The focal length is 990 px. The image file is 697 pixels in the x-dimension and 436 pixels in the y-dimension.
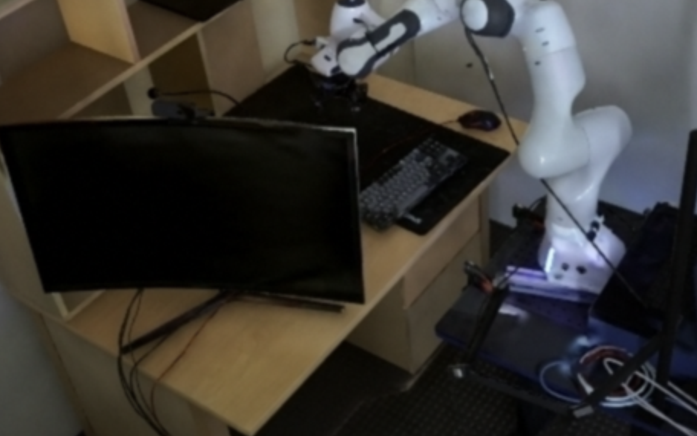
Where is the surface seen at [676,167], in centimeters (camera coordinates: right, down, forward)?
(98.2, -15.1, 293.9)

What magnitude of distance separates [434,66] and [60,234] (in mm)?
1591

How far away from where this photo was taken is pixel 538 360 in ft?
7.021

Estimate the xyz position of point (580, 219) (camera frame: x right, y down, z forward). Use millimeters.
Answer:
(505, 3, 2142)

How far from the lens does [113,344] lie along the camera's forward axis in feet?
7.456

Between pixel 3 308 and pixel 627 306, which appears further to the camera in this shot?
pixel 3 308

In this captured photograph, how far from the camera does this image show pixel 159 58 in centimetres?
254.2

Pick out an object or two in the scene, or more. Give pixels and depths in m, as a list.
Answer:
- black computer mouse (482, 123): 2.731 m
- curved monitor (278, 198): 2.015 m
- black gooseneck microphone (152, 94): 2.583 m
- webcam (176, 112): 1.936 m

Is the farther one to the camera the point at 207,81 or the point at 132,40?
the point at 207,81

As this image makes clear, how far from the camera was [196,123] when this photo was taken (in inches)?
76.83

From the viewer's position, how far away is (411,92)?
2.923 meters

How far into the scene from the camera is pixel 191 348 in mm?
2241

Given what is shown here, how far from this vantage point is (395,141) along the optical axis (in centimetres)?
274.4

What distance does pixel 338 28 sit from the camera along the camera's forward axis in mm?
2378

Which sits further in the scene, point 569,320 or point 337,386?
point 337,386

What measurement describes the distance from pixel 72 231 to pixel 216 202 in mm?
329

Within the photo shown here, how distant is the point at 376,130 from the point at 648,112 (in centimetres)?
81.0

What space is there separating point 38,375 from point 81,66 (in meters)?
0.928
